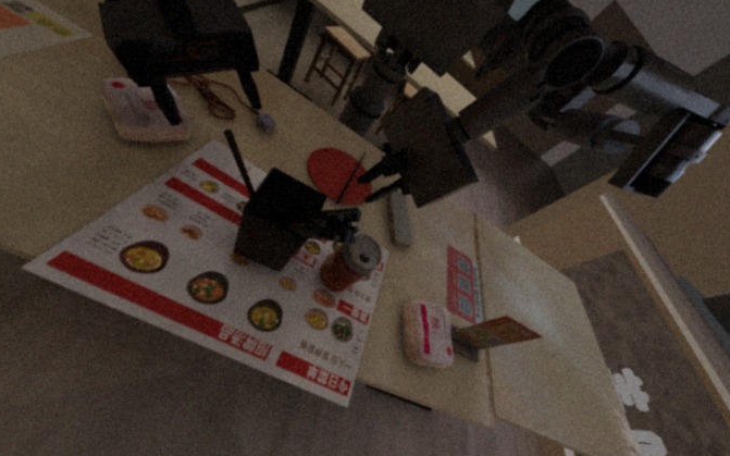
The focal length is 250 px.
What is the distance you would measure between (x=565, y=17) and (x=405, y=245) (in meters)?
0.452

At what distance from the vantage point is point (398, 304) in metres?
0.517

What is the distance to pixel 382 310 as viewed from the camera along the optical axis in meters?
0.489

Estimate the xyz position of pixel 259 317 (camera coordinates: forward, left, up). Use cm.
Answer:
(37.6, 15.4, -13.1)

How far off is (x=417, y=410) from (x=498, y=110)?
4.516ft

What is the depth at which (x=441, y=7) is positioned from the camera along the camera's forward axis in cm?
54.5

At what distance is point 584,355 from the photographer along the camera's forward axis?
2.605ft

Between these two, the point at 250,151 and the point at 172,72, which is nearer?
the point at 172,72

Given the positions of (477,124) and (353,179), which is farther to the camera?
(353,179)

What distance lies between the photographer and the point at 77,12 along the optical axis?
18.25 inches

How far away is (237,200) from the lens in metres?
0.445

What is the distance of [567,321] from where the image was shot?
84.3 cm

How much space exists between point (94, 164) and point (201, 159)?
131 mm

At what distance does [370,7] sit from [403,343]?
2.697ft

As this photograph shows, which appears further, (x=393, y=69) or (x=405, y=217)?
(x=393, y=69)

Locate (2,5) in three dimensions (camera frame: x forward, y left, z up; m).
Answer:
(0.402, 0.575, 0.354)

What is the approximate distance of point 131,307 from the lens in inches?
12.28
